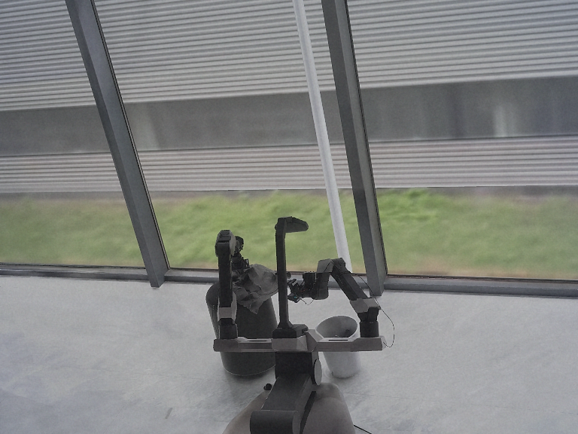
<question>20 ft: is point column 173, row 359 farther than that from the camera?</question>
<answer>no</answer>
<question>Which one's nearer, point column 338, row 42 or point column 65, row 334? Answer in a sentence.</question>
<answer>Point column 338, row 42 and point column 65, row 334 differ in depth, and the closer of them is point column 338, row 42.</answer>
<question>closer to camera: point column 407, row 346 or point column 466, row 432? Answer in a sentence.</question>
<answer>Between point column 407, row 346 and point column 466, row 432, the one closer to the camera is point column 466, row 432.</answer>
<question>what depth is point column 101, row 321 at
Answer in a sentence.</question>
<answer>From the lens, point column 101, row 321 is about 16.8 ft away.</answer>
<question>Work out how far point column 317, row 319 is from the camera's viewpoint. Answer in a sentence.</question>
<answer>In this image, the depth of point column 317, row 319 is roughly 15.3 ft.</answer>
